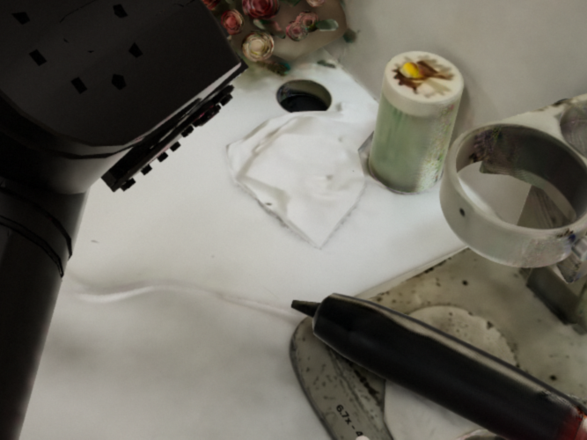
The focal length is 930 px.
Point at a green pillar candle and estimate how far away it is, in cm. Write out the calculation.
Position in the image: (433, 96)
Endpoints: (396, 190), (430, 52)
Span in the image = sqrt((430 - 396)^2 + (190 - 52)^2) = 142 px
Actual span: about 12.5 cm
Depth = focal length * actual span / span in the image = 930 * 12.5 / 142 = 81.9 cm
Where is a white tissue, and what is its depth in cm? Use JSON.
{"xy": [307, 171], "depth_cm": 80.5}
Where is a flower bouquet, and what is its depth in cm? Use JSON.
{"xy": [270, 7], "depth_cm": 85.0}
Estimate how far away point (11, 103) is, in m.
0.274
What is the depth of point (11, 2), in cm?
29.2
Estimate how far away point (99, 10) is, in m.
0.311
